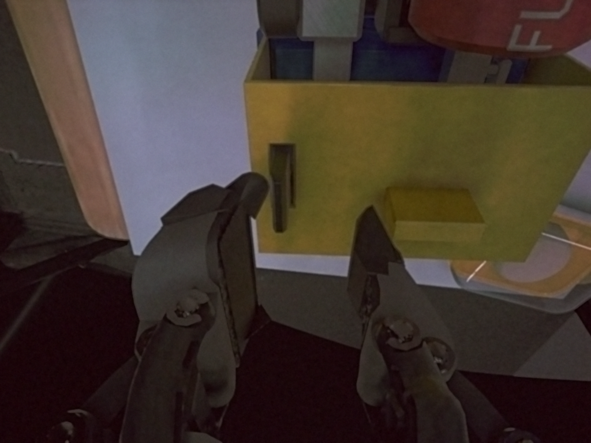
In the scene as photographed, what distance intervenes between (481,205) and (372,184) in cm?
5.0

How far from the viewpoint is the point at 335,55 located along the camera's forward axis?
0.162 m

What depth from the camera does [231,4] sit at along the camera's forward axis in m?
0.253

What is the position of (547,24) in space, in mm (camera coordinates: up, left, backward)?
(59, -76, -113)

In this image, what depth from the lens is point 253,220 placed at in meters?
0.378

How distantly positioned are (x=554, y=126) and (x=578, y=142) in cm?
1.4

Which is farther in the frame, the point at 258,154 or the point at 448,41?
the point at 258,154

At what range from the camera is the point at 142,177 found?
351 millimetres

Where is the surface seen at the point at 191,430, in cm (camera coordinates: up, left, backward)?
(-4.1, 2.0, -7.3)

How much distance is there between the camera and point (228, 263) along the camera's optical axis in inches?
3.79

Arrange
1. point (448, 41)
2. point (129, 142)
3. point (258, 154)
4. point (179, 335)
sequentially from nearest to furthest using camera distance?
point (179, 335), point (448, 41), point (258, 154), point (129, 142)

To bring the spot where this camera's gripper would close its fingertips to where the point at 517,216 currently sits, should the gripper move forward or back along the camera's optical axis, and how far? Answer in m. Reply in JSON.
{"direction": "forward", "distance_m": 0.035}

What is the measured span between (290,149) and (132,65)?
18.6 centimetres

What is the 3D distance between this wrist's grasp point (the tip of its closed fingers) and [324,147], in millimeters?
36

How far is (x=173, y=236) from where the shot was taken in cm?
8.8

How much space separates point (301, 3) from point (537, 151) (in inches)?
4.31

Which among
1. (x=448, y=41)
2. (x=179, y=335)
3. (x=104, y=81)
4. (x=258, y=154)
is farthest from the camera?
(x=104, y=81)

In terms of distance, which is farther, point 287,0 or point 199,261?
point 287,0

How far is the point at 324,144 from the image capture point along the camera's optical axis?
0.150 m

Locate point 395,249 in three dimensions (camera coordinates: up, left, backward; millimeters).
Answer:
(-8, -30, -112)

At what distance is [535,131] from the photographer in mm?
142

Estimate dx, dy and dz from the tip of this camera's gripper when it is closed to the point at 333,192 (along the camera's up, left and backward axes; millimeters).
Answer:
(13, -12, -32)

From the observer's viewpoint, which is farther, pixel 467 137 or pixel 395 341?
pixel 467 137

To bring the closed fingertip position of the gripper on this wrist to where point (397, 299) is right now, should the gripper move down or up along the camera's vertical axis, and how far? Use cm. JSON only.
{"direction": "down", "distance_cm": 2.0}

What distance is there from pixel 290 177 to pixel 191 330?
0.337ft

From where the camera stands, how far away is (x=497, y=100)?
0.135 metres

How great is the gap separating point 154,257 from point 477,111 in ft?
0.404
